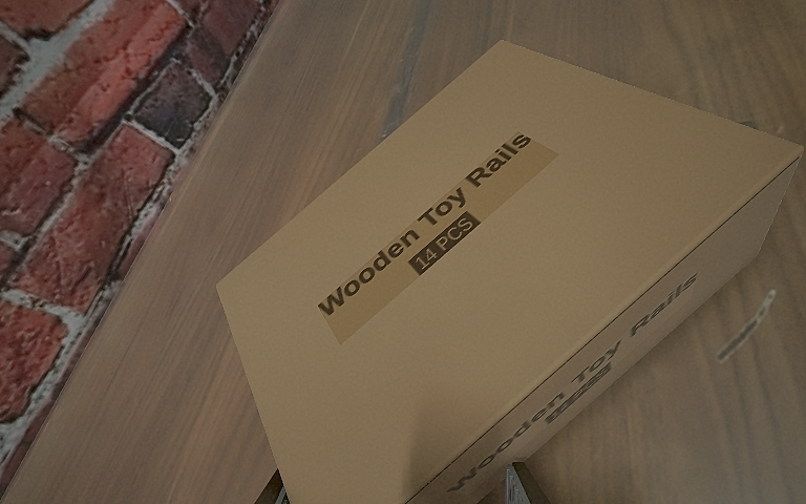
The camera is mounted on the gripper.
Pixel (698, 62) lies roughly 28.0 cm from the fingertips.
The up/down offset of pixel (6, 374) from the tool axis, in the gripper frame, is 1.0 cm down.
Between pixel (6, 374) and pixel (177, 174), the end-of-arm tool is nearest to pixel (6, 374).
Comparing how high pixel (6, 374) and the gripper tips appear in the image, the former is higher.
